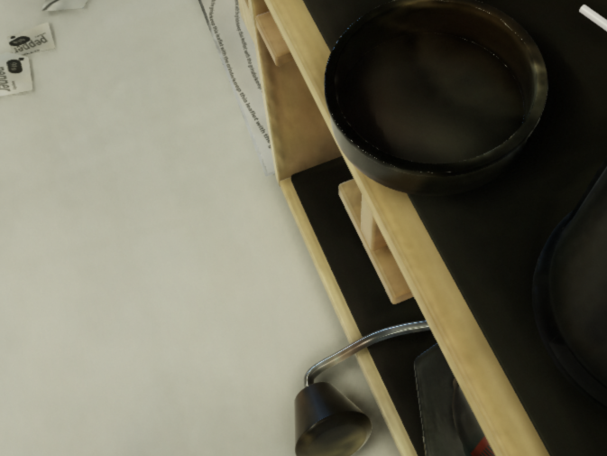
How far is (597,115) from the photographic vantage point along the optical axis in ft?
0.814

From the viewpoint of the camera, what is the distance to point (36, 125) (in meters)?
0.500

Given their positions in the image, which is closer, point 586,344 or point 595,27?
point 586,344

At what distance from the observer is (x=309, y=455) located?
14.82 inches

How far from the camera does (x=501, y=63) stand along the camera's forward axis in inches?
10.13

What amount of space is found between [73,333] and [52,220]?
77 mm

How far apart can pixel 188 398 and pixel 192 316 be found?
47mm

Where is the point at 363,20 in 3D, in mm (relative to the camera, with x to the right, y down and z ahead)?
(20, -70, 251)

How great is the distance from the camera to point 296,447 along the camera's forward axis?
37.3cm

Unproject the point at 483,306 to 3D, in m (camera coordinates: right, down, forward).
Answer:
(0.053, 0.023, 0.222)

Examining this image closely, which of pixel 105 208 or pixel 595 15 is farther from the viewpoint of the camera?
pixel 105 208

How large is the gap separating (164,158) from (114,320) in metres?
0.110

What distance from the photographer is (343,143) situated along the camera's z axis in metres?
0.242

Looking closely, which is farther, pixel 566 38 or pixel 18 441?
pixel 18 441

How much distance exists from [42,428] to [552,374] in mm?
296

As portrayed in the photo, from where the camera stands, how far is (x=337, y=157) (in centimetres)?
46.2

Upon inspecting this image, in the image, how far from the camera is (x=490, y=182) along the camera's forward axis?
24.0 cm
